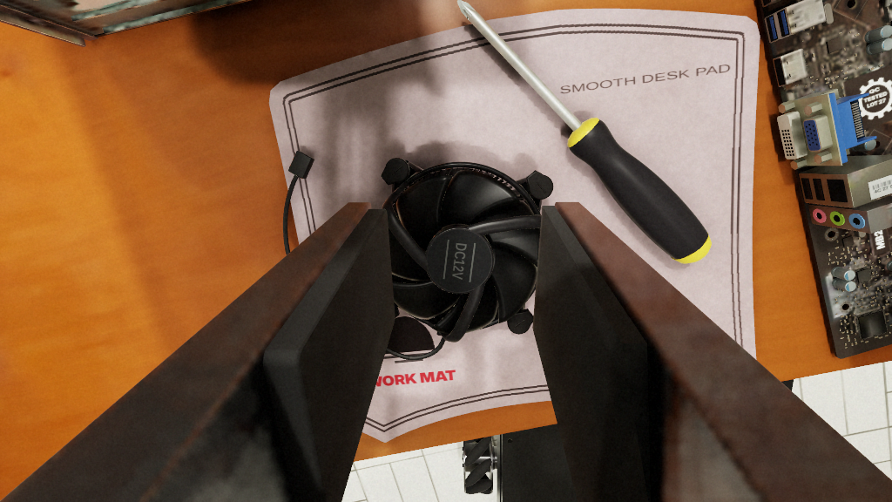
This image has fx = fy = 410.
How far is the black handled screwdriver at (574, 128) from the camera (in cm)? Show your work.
Physical size ~ 15.5 cm
Endpoints: (495, 48), (703, 257)
Size in the image = sqrt((703 - 495)**2 + (257 - 48)**2) = 295 px
Depth = focal length * physical size / size in the image = 410 * 15.5 / 295 = 21.5 cm
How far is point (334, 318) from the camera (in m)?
0.04
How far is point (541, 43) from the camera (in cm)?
22.2
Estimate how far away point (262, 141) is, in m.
0.24
